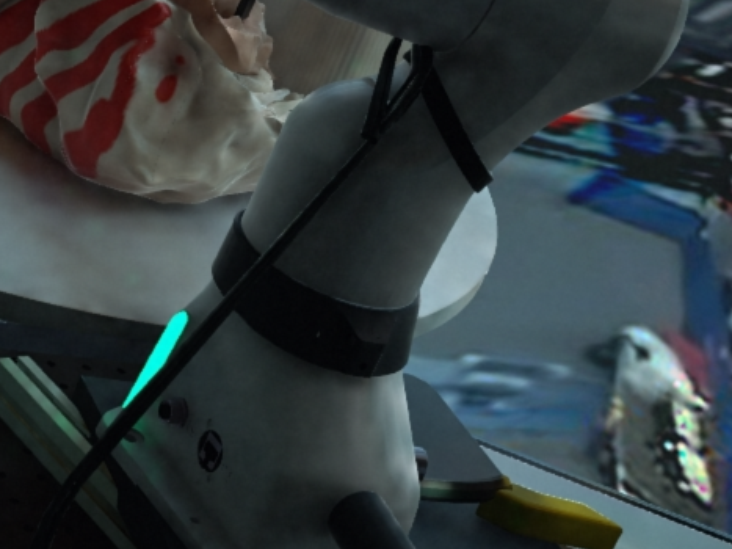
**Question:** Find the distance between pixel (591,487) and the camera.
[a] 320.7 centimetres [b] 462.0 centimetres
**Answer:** [a]

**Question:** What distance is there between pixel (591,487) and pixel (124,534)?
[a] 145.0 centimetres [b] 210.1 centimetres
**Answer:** [b]

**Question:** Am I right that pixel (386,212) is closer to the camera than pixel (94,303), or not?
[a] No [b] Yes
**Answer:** [b]

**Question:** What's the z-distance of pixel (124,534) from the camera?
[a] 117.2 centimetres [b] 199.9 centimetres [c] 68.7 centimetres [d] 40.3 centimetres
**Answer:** [a]

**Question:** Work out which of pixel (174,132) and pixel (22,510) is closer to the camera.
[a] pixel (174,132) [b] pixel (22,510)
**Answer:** [b]

